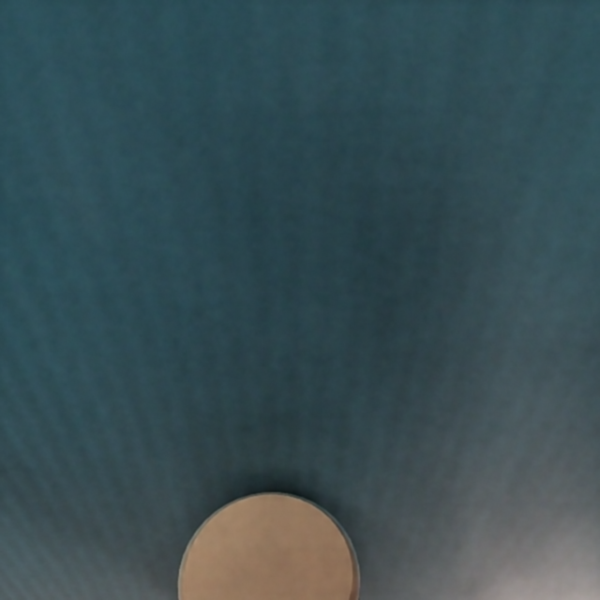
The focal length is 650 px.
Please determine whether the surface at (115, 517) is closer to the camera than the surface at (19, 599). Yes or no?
Yes.

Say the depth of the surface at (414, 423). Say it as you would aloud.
Six centimetres.

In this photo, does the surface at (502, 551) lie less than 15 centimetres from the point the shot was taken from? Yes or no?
Yes.

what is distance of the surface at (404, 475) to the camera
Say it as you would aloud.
Seven centimetres.

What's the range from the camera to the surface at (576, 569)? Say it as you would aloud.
Eight centimetres.

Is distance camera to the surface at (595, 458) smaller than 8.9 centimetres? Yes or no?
Yes.

